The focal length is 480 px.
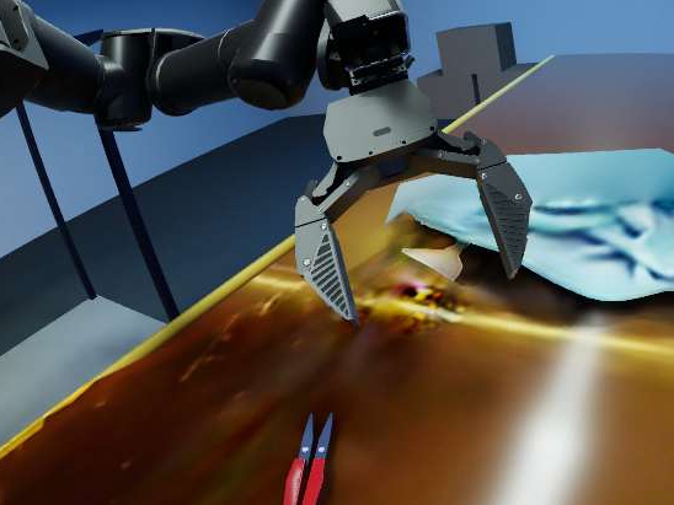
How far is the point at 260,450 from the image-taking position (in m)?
0.309

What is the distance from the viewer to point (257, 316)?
467mm

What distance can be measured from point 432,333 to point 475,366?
0.056 m

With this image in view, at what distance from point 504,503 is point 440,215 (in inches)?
12.11

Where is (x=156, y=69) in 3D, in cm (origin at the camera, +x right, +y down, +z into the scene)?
(-21.2, -21.5, 51.3)

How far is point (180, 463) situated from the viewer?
306mm

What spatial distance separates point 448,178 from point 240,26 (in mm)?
297

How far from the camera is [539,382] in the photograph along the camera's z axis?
0.308 metres

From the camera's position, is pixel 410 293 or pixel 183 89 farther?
pixel 183 89

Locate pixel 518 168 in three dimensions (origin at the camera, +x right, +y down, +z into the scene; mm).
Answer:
(212, -97, 532)

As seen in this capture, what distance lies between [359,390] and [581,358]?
0.542 ft

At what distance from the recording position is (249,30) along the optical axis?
1.350 feet

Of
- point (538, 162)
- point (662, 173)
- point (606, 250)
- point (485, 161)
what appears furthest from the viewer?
point (538, 162)

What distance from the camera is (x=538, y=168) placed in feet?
1.695

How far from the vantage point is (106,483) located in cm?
29.5

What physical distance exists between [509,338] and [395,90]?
0.684 ft

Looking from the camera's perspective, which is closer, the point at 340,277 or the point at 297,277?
the point at 340,277

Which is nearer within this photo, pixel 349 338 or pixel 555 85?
pixel 349 338

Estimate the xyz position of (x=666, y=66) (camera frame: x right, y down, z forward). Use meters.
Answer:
(1.104, -0.608, 1.271)

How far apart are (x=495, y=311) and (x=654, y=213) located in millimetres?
188

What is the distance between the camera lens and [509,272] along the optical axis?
1.015 feet

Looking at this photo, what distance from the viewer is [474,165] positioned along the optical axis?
0.325 meters

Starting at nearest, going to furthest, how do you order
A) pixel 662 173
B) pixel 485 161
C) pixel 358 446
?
pixel 358 446 → pixel 485 161 → pixel 662 173
